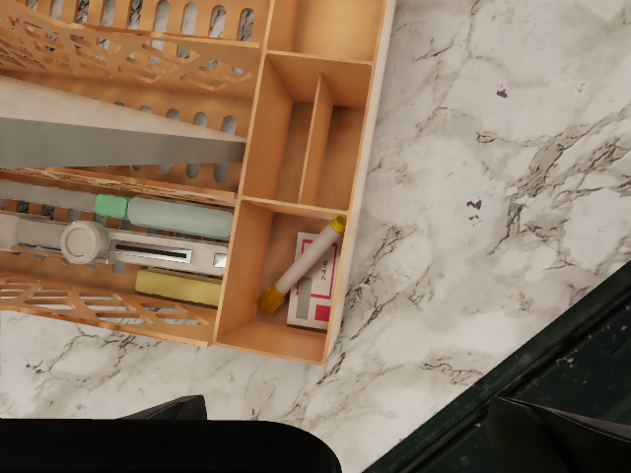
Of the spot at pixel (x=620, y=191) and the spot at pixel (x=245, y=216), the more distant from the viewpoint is the spot at pixel (x=620, y=191).
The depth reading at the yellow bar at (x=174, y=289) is 31.8 cm.
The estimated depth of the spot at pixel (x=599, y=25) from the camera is 30.9 cm.
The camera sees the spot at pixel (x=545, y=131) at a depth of 31.2 cm.
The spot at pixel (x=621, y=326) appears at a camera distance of 30.4 cm.
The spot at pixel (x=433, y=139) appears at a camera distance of 32.2 cm.
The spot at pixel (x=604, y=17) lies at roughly 30.8 cm from the camera.
